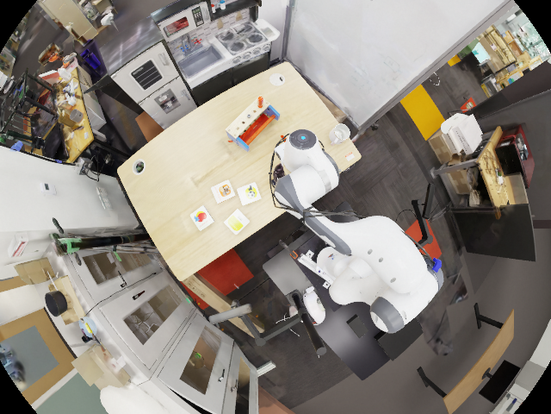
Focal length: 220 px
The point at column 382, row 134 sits 202.3 centimeters from the camera.
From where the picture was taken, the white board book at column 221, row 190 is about 106.2 centimeters away.
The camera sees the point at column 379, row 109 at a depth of 139.9 centimeters.
